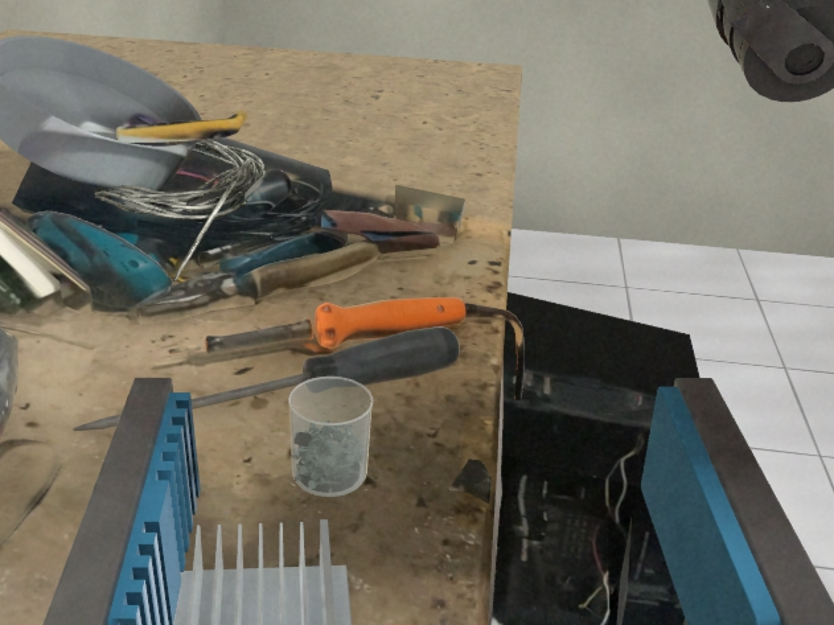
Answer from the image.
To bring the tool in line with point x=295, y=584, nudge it left.
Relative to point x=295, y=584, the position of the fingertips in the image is higher.
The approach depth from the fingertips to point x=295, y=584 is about 210 mm.
